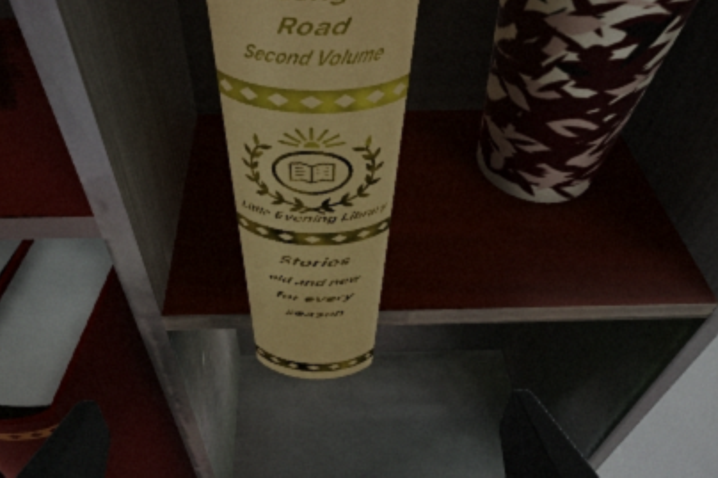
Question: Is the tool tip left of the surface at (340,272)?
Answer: yes

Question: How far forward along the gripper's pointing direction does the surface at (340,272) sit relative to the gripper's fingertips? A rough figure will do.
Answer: approx. 3 in

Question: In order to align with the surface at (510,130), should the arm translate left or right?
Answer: right

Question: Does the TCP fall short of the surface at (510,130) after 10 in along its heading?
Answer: no

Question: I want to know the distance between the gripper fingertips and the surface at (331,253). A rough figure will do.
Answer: approx. 3 in

